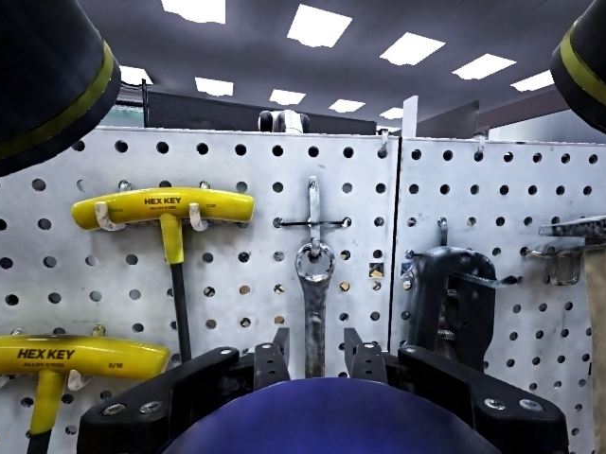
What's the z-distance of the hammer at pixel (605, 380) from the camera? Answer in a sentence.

Along the camera's viewing axis, the hammer at pixel (605, 380) is 16.6 cm out.

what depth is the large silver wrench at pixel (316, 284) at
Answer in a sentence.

The distance between the camera and the large silver wrench at pixel (316, 284) comes out to 15.3 cm.

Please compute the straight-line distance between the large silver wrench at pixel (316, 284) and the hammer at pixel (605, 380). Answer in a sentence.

The distance separating the large silver wrench at pixel (316, 284) and the hammer at pixel (605, 380) is roughly 21.9 cm.

